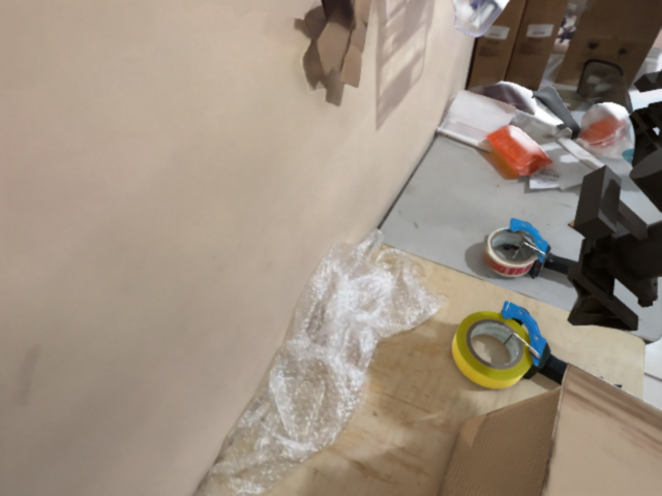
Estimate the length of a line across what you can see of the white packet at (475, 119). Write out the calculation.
Physical span ≈ 15.1 cm
Edges: (467, 143), (485, 96)
Span in pixels = √((485 - 467)² + (143 - 96)²) = 50 px
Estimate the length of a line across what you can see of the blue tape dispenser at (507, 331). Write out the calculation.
Physical span ≈ 14.4 cm
Edges: (506, 300), (511, 385)
Span in pixels = √((511 - 506)² + (385 - 300)²) = 85 px
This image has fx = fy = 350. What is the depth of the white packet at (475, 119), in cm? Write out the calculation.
Depth = focal length · physical span / span in pixels = 350 · 15.1 / 50 = 105.7 cm
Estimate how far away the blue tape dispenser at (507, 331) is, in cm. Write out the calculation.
Depth = focal length · physical span / span in pixels = 350 · 14.4 / 85 = 59.3 cm
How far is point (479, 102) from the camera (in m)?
1.02
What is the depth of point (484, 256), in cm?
75.0
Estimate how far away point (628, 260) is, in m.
0.38
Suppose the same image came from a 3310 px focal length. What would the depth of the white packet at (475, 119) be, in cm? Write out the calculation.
Depth = focal length · physical span / span in pixels = 3310 · 15.1 / 50 = 999.6 cm
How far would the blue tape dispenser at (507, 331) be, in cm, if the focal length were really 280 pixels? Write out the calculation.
Depth = focal length · physical span / span in pixels = 280 · 14.4 / 85 = 47.4 cm
